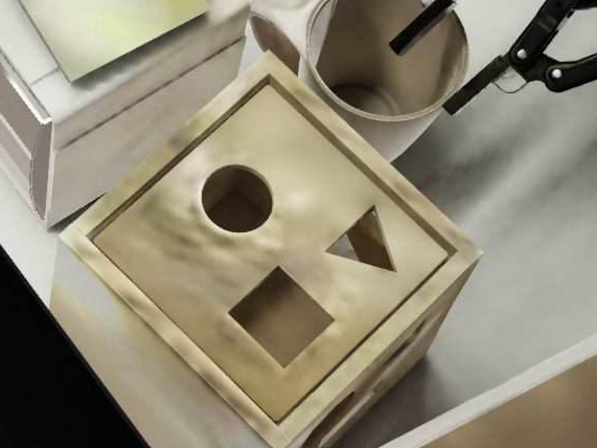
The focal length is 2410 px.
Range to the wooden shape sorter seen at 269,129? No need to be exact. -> 44 in
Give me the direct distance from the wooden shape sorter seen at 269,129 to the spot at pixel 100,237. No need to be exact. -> 4 in
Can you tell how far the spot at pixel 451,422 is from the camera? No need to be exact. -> 43 in
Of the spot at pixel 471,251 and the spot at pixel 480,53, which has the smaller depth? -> the spot at pixel 471,251
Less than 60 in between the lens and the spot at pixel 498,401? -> yes
